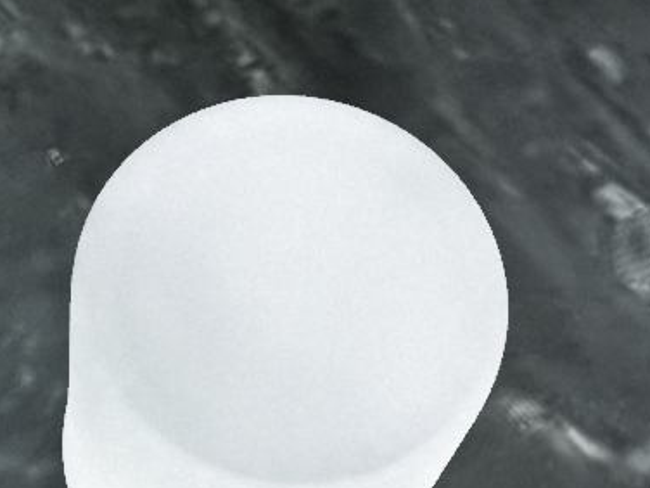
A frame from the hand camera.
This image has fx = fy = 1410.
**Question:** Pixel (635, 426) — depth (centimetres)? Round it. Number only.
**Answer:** 29

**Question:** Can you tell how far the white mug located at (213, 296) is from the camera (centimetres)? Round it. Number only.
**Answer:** 20

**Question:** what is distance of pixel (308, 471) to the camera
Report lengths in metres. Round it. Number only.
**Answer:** 0.19

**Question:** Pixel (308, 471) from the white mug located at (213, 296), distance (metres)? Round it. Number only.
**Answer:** 0.03

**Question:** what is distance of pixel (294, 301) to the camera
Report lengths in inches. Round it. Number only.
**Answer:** 8

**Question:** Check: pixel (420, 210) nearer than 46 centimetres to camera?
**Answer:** yes

